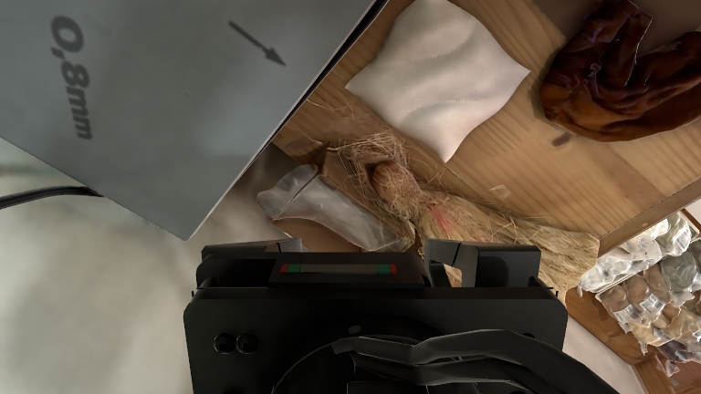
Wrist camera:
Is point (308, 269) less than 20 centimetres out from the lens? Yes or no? yes
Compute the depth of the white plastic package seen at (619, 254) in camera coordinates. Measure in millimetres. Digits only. 799
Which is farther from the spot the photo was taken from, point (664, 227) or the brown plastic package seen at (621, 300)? brown plastic package seen at (621, 300)
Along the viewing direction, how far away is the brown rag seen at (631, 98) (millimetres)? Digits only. 408
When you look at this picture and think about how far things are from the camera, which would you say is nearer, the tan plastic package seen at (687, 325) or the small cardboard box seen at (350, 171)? small cardboard box
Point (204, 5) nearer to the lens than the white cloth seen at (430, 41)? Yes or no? yes
